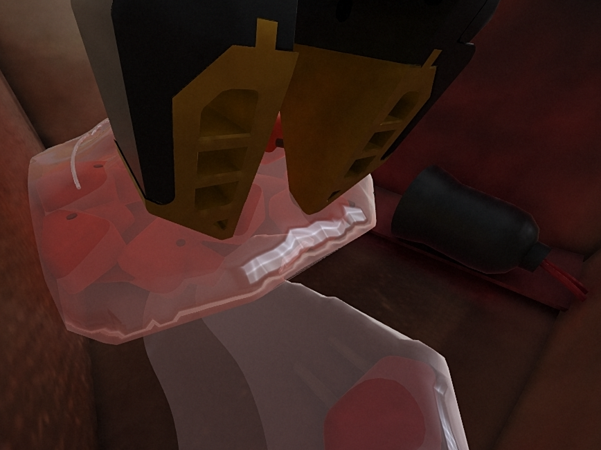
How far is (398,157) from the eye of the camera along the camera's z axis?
0.617 feet

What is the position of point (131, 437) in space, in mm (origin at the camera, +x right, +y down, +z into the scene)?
(-47, 58, 69)

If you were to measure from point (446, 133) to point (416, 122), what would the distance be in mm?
87

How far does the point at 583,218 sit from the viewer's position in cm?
13.6

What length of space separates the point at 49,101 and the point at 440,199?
22.3 cm

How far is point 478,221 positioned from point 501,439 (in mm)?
74

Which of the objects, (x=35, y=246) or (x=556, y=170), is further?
(x=556, y=170)

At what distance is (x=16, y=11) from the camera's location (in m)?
0.129

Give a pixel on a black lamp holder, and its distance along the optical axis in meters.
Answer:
(459, 210), 0.120 meters

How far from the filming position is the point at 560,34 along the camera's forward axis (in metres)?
0.119

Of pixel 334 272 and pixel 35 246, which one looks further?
pixel 334 272

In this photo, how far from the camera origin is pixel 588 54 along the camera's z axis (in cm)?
11.6

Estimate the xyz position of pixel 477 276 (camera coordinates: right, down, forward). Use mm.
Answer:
(81, 24, 129)

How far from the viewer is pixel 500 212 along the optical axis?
11.4cm

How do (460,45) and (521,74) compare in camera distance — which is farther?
(521,74)

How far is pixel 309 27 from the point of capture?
0.279ft

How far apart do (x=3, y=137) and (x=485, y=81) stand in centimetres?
21.6

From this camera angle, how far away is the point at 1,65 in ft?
0.434
